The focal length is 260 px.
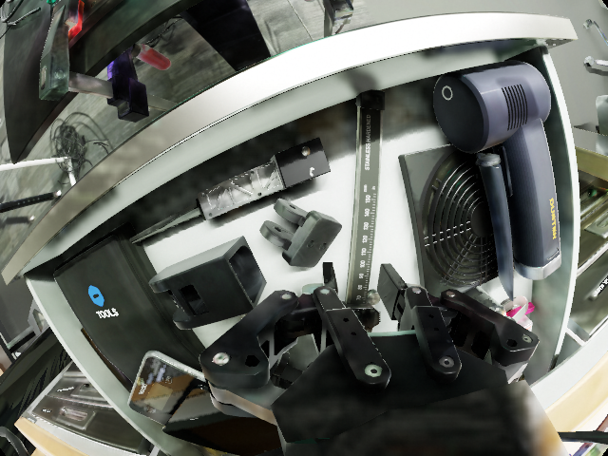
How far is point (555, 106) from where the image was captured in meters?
0.107

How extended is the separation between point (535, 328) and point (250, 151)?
1.158 ft

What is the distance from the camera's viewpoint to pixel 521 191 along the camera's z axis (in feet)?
0.439

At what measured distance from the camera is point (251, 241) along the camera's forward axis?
196 millimetres

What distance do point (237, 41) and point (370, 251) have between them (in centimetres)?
38.6

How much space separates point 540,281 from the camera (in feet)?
0.605

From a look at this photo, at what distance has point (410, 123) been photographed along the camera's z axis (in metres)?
0.168

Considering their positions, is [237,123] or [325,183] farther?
[325,183]

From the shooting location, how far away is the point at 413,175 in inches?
6.52

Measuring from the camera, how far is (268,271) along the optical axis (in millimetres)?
202

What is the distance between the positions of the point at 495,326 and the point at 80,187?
0.228 meters

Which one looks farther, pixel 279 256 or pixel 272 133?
pixel 279 256

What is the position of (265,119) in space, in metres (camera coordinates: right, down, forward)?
(-0.022, -0.062, 0.137)

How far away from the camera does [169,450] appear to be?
0.227 meters

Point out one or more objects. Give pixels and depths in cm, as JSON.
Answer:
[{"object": "caliper", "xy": [364, 198], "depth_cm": 17.7}]

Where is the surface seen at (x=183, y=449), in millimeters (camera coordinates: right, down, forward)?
(-175, 323, 249)

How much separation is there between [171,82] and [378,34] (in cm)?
110.4

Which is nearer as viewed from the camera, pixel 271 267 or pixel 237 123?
pixel 237 123
